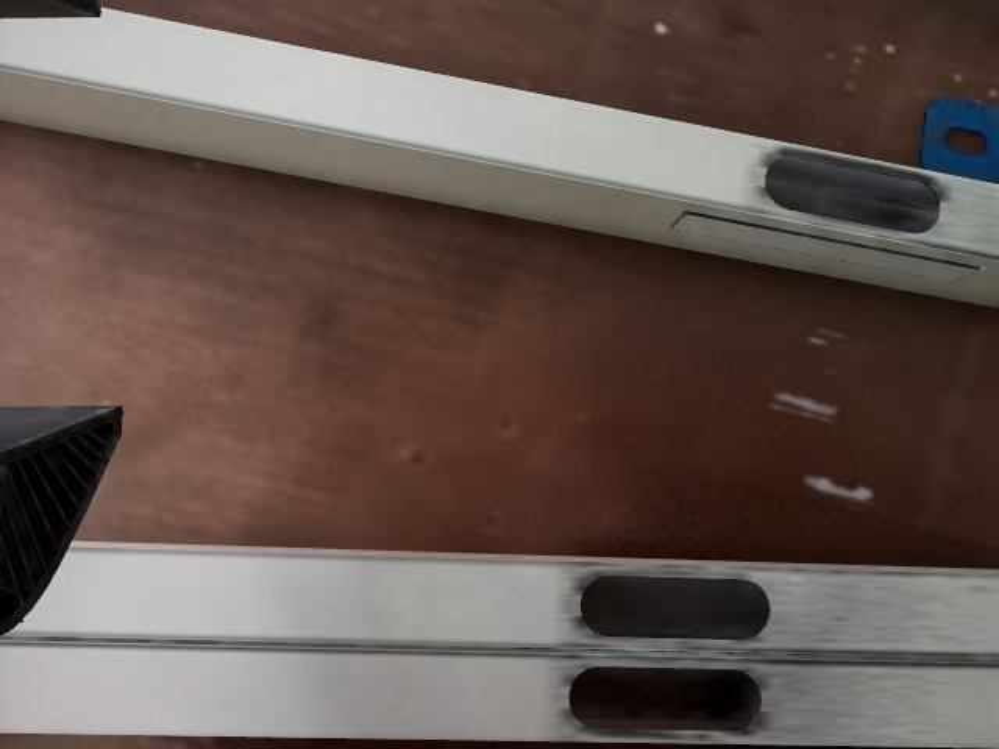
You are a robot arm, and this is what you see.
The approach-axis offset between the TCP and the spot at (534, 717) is 5.1 cm.
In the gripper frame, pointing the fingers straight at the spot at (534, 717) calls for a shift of 7.7 cm to the right and 10.9 cm down.
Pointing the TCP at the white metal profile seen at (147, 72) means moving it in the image up.
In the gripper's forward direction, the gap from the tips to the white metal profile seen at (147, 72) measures 7.0 cm.
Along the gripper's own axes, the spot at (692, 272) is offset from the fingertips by 11.4 cm to the right, 1.5 cm down and 12.7 cm forward.
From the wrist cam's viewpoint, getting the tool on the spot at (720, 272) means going down.
